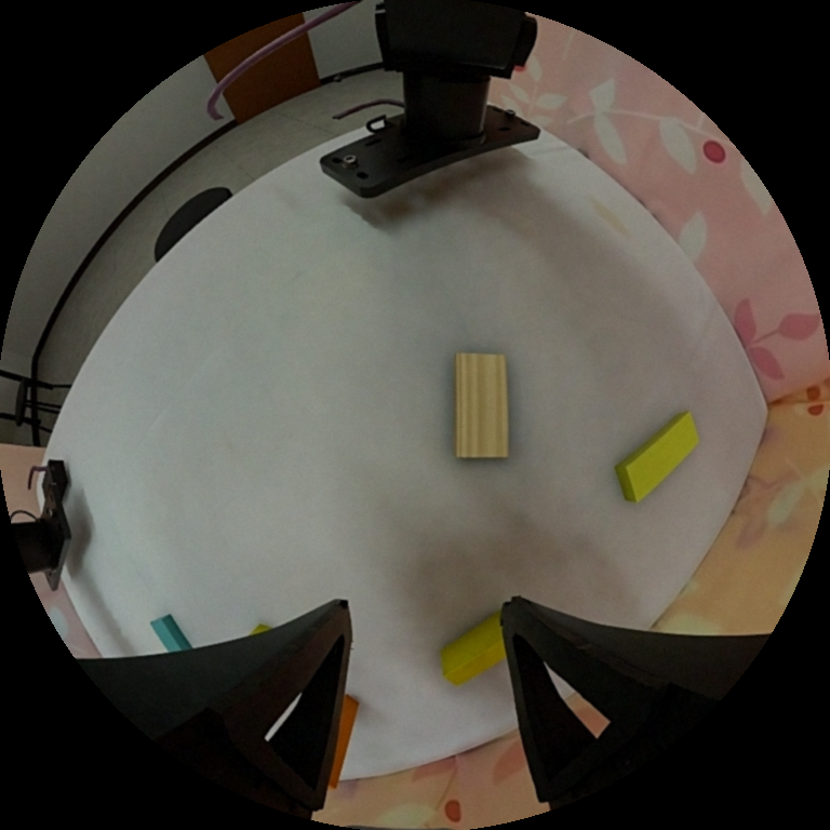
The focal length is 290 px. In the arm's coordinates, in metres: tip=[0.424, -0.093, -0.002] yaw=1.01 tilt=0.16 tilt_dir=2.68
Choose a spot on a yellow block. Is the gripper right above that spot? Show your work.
Yellow block: at (457, 671)
Going straight down, the gripper lands at: (423, 538)
Offset right in the picture: about 0.020 m
Offset up in the picture: about -0.083 m
Picture right, in the arm's axes = (cos(yaw), sin(yaw)) = (cos(1.01), sin(1.01)) = (0.532, 0.847)
Picture up, in the arm's axes = (-sin(yaw), cos(yaw)) = (-0.847, 0.532)
Move = offset right * picture right + offset up * picture up = 0.020 * (0.532, 0.847) + (-0.083) * (-0.847, 0.532) = (0.081, -0.027) m
Target = tip + move = (0.424, -0.093) + (0.081, -0.027) = (0.505, -0.120) m
Length of the move = sqrt(0.081^2 + (-0.027)^2) = 0.085 m
Lined up (within 0.02 m)? 0.085 >= 0.02, so no
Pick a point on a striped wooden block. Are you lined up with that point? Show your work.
Striped wooden block: at (472, 370)
Going straight down, the gripper lands at: (423, 538)
Offset right in the picture: about 0.028 m
Offset up in the picture: about 0.099 m
Picture right, in the arm's axes = (cos(yaw), sin(yaw)) = (cos(1.01), sin(1.01)) = (0.532, 0.847)
Picture up, in the arm's axes = (-sin(yaw), cos(yaw)) = (-0.847, 0.532)
Move = offset right * picture right + offset up * picture up = 0.028 * (0.532, 0.847) + 0.099 * (-0.847, 0.532) = (-0.069, 0.076) m
Target = tip + move = (0.424, -0.093) + (-0.069, 0.076) = (0.355, -0.017) m
Length of the move = sqrt((-0.069)^2 + 0.076^2) = 0.103 m
Lined up (within 0.02 m)? 0.103 >= 0.02, so no
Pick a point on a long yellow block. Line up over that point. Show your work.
Long yellow block: at (678, 436)
Going straight down, the gripper lands at: (423, 538)
Offset right in the picture: about 0.193 m
Offset up in the picture: about 0.057 m
Picture right, in the arm's axes = (cos(yaw), sin(yaw)) = (cos(1.01), sin(1.01)) = (0.532, 0.847)
Picture up, in the arm's axes = (-sin(yaw), cos(yaw)) = (-0.847, 0.532)
Move = offset right * picture right + offset up * picture up = 0.193 * (0.532, 0.847) + 0.057 * (-0.847, 0.532) = (0.054, 0.194) m
Target = tip + move = (0.424, -0.093) + (0.054, 0.194) = (0.478, 0.101) m
Length of the move = sqrt(0.054^2 + 0.194^2) = 0.201 m
Already lined up (within 0.02 m)? 0.201 >= 0.02, so no
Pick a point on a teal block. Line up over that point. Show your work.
Teal block: at (175, 637)
Going straight down, the gripper lands at: (423, 538)
Offset right in the picture: about -0.222 m
Offset up in the picture: about -0.129 m
Picture right, in the arm's axes = (cos(yaw), sin(yaw)) = (cos(1.01), sin(1.01)) = (0.532, 0.847)
Picture up, in the arm's axes = (-sin(yaw), cos(yaw)) = (-0.847, 0.532)
Move = offset right * picture right + offset up * picture up = -0.222 * (0.532, 0.847) + (-0.129) * (-0.847, 0.532) = (-0.009, -0.257) m
Target = tip + move = (0.424, -0.093) + (-0.009, -0.257) = (0.415, -0.350) m
Length of the move = sqrt((-0.009)^2 + (-0.257)^2) = 0.257 m
Already lined up (within 0.02 m)? 0.257 >= 0.02, so no
